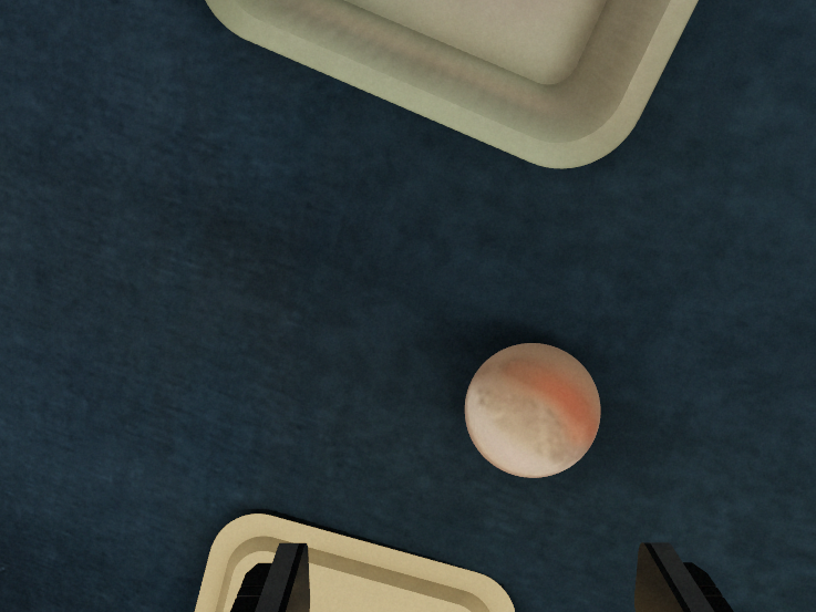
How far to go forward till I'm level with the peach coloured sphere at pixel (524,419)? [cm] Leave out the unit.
13.1
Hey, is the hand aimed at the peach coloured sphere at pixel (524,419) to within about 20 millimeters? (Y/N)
N
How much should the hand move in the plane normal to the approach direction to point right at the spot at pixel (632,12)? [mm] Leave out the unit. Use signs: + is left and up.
-68, 157
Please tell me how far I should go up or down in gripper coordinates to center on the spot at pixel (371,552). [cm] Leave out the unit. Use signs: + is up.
-12.1
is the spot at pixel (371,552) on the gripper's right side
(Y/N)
N
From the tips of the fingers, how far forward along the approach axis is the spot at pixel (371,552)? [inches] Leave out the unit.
8.6
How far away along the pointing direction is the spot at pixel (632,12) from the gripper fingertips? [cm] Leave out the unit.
13.4
